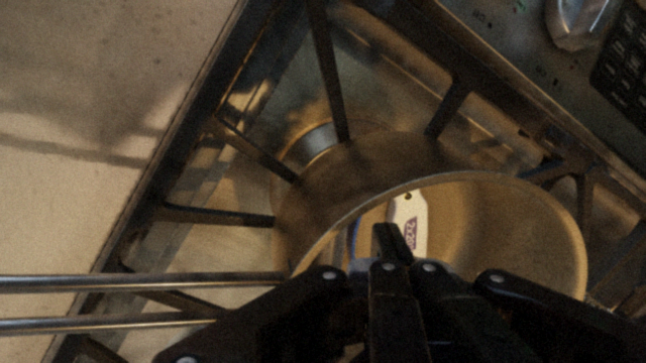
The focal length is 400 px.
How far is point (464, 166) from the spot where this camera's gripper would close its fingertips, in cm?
6.4

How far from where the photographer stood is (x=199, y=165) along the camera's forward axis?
12.11 inches

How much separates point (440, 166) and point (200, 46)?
0.18m

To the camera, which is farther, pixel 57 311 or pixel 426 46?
pixel 57 311

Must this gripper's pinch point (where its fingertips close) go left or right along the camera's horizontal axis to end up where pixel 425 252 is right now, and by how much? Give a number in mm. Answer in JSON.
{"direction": "right", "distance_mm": 52}

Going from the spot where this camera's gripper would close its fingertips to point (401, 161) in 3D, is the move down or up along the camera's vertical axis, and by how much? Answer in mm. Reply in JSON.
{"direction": "up", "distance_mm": 37}

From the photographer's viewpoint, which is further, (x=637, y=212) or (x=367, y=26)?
(x=637, y=212)

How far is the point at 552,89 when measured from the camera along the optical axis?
302mm

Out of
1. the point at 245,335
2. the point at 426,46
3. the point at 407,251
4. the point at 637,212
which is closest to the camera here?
the point at 245,335

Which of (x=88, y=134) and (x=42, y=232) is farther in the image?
(x=42, y=232)

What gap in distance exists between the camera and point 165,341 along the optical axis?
15.70 inches

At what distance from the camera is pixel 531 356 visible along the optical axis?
0.261 ft

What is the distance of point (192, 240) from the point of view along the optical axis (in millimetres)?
362

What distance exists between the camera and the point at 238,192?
0.35 m

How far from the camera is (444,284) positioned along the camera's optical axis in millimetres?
113

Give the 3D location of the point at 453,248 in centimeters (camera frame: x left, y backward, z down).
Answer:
(-10.4, -32.1, 5.4)

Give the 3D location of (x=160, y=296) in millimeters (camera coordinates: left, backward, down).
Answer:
(117, -291, 84)

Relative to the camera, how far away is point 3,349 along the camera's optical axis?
0.33m

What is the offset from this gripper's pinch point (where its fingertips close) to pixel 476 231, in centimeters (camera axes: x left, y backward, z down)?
(-9.3, -13.9, 1.2)

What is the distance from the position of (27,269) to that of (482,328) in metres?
0.35

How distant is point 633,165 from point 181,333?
1.450ft

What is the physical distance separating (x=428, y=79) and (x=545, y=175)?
122 millimetres

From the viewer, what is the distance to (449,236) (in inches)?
12.50

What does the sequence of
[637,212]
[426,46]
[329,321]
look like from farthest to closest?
1. [637,212]
2. [426,46]
3. [329,321]

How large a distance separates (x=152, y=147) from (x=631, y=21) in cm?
39.8

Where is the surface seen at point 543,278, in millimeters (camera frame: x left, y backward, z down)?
(-134, -244, 59)

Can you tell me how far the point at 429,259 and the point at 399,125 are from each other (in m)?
0.23
